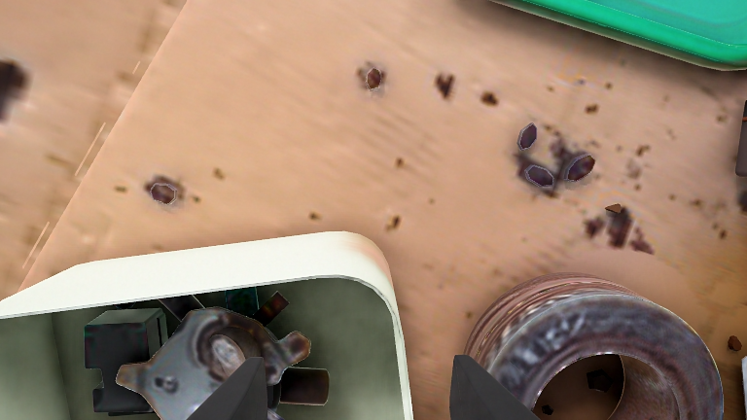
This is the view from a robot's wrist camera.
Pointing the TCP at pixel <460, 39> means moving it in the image up.
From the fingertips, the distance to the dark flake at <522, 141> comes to 12.9 centimetres.
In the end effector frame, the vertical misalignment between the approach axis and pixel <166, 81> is 3.3 centimetres up.
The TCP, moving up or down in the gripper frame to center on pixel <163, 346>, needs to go 4.3 centimetres down.
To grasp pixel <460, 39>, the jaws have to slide right.
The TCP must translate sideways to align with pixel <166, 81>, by 7.0 centimetres left.
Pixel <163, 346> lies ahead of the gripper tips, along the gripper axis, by 6.5 centimetres.
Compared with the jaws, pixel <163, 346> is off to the left.
